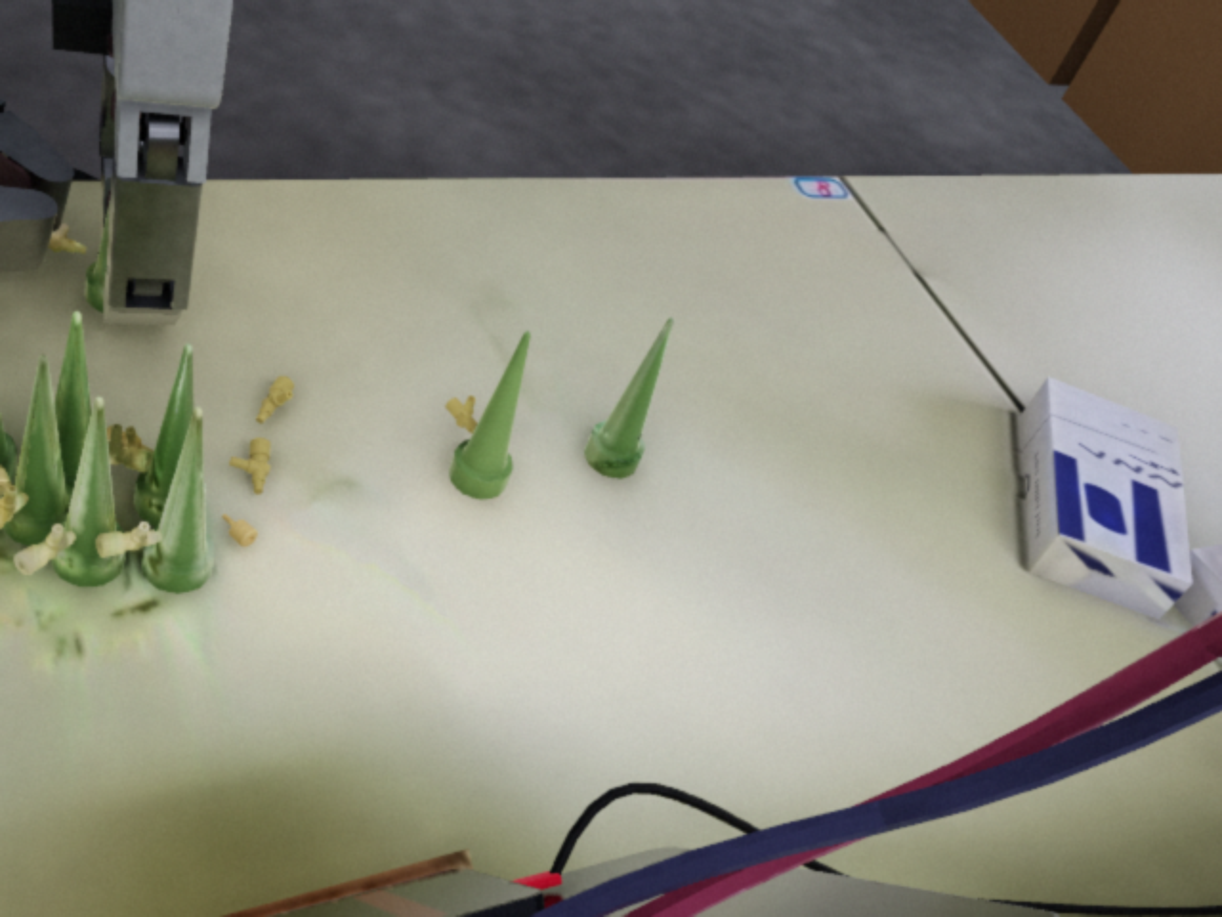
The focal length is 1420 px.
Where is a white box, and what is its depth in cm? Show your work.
Position in the image: (1102, 446)
Opposite edges: (1025, 501), (1183, 493)
Size in the image = √((1183 − 1025)² + (501 − 493)²) = 158 px
Actual size ≈ 9.3 cm
Distance from the camera = focal length × actual size ÷ size in the image = 1420 × 9.3 ÷ 158 = 83.6 cm
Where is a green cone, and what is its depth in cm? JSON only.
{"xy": [182, 532], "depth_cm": 59.7}
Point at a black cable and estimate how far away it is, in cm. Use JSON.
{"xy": [720, 816], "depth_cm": 53.1}
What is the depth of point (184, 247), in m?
0.64
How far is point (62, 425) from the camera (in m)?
0.61
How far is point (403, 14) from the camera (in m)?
2.45
